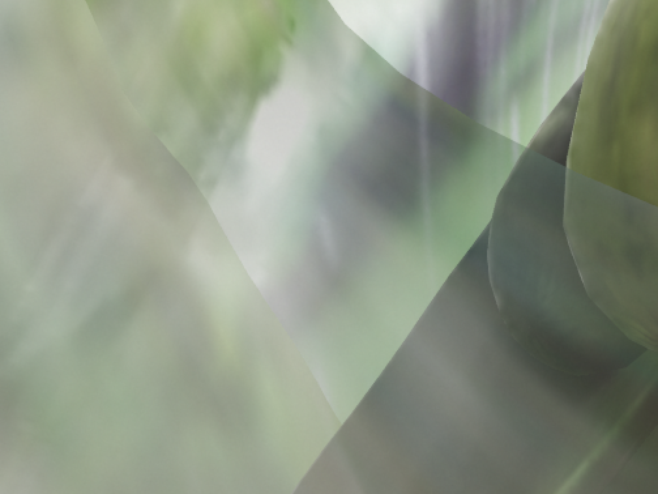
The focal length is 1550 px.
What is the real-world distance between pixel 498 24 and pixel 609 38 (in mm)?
208

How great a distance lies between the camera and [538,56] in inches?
14.96

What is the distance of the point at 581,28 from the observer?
39.1 cm

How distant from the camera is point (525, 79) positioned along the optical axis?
1.245ft

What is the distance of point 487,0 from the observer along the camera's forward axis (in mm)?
352

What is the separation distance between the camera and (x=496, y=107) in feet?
1.226

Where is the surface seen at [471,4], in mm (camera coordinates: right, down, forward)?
(32, -55, 348)

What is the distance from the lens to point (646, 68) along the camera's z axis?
0.478 feet

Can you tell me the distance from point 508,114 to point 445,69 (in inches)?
1.36

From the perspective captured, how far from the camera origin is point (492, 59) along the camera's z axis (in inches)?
14.31

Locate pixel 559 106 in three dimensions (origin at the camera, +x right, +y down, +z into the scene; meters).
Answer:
(0.027, -0.016, 0.181)

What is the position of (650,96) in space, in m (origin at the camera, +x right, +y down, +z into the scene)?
(0.030, -0.014, 0.144)

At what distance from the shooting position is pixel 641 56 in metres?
0.147

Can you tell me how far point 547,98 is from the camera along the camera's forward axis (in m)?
0.393
